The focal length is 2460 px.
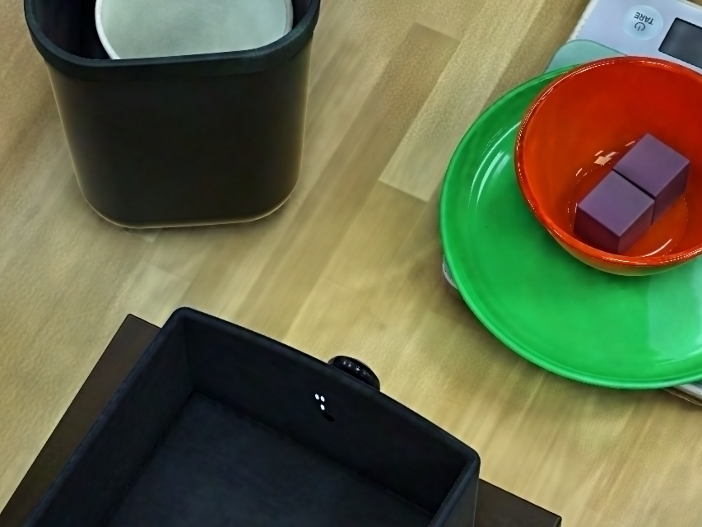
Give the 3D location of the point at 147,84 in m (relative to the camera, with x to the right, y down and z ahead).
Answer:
(-0.087, -0.076, 1.052)

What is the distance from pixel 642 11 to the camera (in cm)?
122.4

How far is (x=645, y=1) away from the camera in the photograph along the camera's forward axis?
1227mm

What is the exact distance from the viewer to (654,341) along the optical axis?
1119 millimetres

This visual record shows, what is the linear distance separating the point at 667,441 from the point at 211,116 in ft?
0.844

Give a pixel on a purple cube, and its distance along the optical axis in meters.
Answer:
(670, 170), 1.124 meters

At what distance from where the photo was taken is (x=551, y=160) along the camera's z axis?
1.141 m

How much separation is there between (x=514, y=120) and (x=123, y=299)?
20.5 cm

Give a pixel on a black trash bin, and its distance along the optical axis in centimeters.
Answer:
(190,166), 111.8 centimeters

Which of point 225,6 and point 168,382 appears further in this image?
point 225,6

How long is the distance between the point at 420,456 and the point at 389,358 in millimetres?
239

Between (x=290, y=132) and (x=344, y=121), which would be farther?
(x=344, y=121)

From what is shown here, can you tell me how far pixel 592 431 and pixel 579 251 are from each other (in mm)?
97

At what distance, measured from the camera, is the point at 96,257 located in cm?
117.8

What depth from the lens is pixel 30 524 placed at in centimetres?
87.9

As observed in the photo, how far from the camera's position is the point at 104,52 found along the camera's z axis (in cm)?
123.0

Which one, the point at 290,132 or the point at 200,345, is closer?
the point at 200,345

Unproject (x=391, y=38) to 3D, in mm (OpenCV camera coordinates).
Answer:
(20, -113, 1239)

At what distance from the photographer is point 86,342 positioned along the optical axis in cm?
115.5
